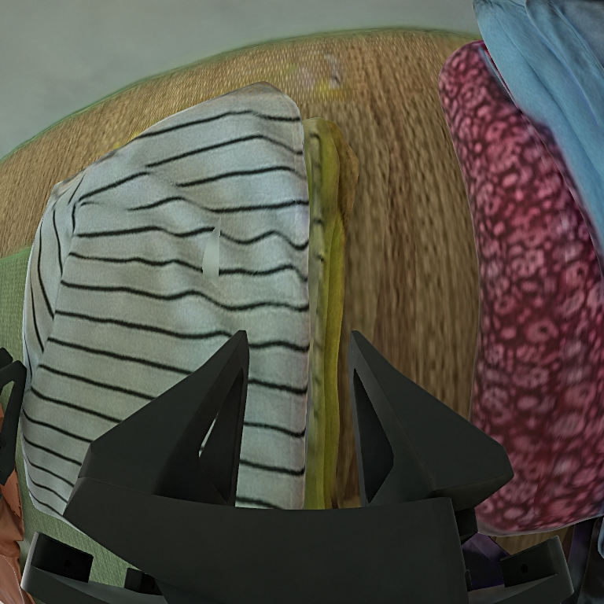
point column 185, row 274 left/right from fingers: Left by 6.5 cm.
point column 39, row 376 camera distance: 15.3 cm.
required lateral move for point column 1, row 399: Left.
